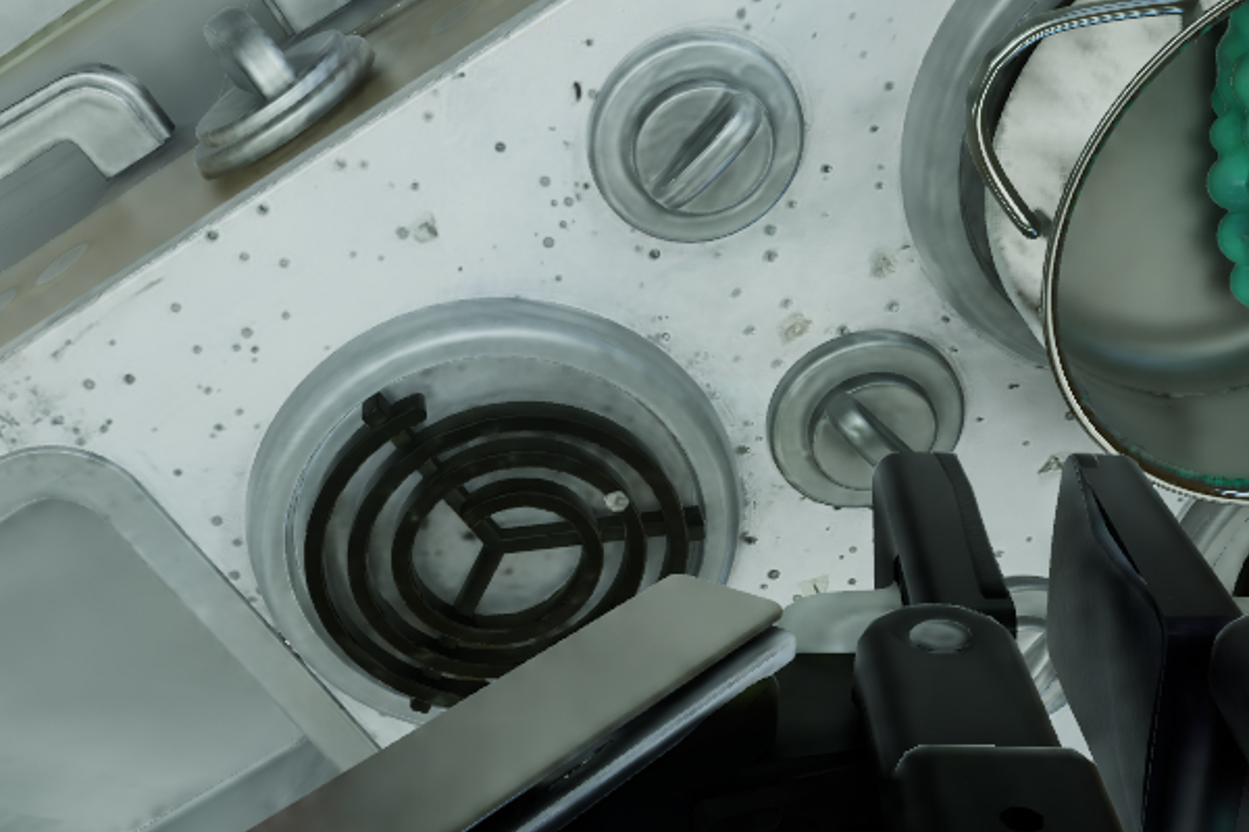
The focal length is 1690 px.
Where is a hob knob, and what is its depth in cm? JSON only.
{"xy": [715, 150], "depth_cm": 39.7}
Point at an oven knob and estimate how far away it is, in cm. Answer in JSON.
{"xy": [240, 50], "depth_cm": 43.5}
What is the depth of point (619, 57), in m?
0.406
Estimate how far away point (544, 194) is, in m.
0.422
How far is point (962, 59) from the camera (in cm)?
40.1
